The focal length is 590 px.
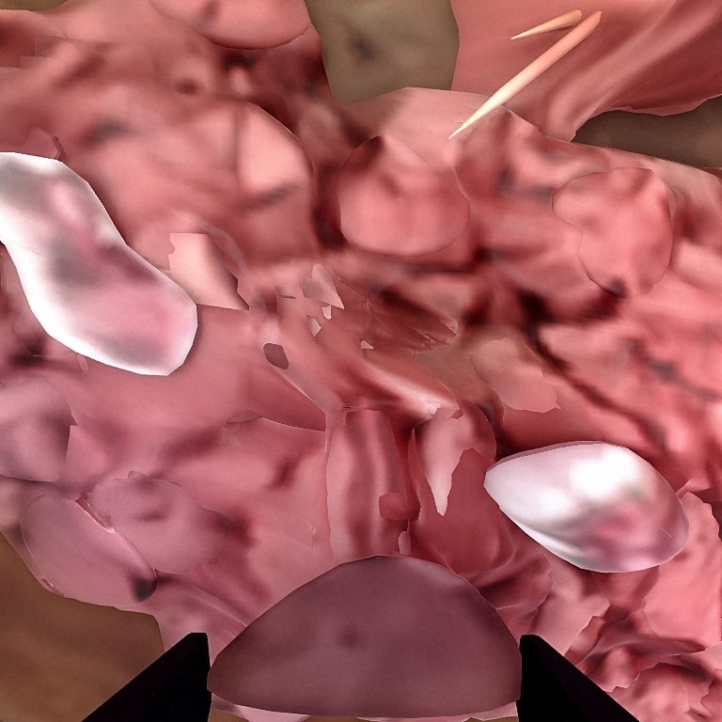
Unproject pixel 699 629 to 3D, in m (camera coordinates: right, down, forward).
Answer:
(0.090, 0.072, 0.156)

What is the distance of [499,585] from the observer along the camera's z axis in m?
0.14

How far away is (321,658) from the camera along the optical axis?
9.8 centimetres

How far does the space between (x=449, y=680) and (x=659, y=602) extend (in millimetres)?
83

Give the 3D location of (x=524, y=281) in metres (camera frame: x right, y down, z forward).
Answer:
(0.042, -0.020, 0.150)

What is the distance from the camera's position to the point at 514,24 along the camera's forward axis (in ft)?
0.45

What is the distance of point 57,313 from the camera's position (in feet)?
0.37

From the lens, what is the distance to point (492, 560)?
4.99 inches

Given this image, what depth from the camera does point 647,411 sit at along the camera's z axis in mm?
137

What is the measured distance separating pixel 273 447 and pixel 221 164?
0.209 ft

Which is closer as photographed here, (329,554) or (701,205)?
(329,554)

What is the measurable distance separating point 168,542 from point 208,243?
83 mm

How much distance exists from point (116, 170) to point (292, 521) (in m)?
0.08

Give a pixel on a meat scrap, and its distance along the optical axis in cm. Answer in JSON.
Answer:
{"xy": [63, 260], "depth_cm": 11.1}

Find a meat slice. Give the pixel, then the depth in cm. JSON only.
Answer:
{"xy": [374, 608], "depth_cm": 9.6}

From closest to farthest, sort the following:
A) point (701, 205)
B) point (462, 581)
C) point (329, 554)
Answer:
point (462, 581) → point (329, 554) → point (701, 205)

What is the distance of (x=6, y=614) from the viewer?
0.621ft

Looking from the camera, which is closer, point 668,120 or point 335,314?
point 335,314

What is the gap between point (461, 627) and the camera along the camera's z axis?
9.6 centimetres
